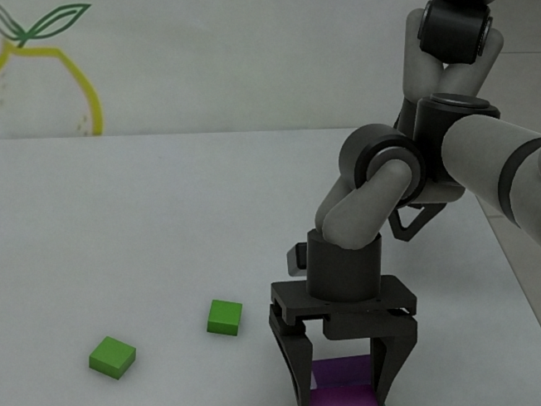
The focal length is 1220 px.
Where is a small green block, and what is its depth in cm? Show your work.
Location: (110, 351)
Opposite edges: (94, 349), (130, 365)
Size in the image = sqrt((130 - 94)^2 + (365 - 349)^2) = 39 px
Real size: about 3.3 cm
Depth = focal length * real size / size in the image = 1220 * 3.3 / 39 = 103.2 cm
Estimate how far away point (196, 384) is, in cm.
105.5
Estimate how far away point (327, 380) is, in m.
1.002
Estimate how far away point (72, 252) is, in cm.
115.3
